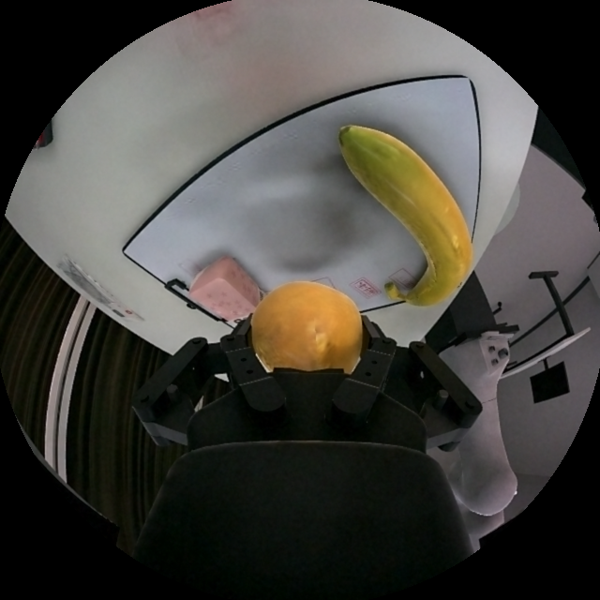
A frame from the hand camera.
The point at [396, 128] appears at a camera distance of 8.0 cm.
The yellow banana seen at [380, 168] appears at a camera distance of 7.8 cm.
The pink tissue pack seen at [222, 282] appears at a camera distance of 15.8 cm.
The point at [438, 380] appears at a camera distance of 7.3 cm.
The point at [151, 217] appears at a camera distance of 12.9 cm.
The point at [252, 364] appears at a camera distance of 8.1 cm.
The real-world distance between the yellow banana seen at [380, 168] and the pink tissue pack seen at [222, 282] is approximately 13.3 cm.
The camera sees the point at [146, 350] at a depth of 50.2 cm.
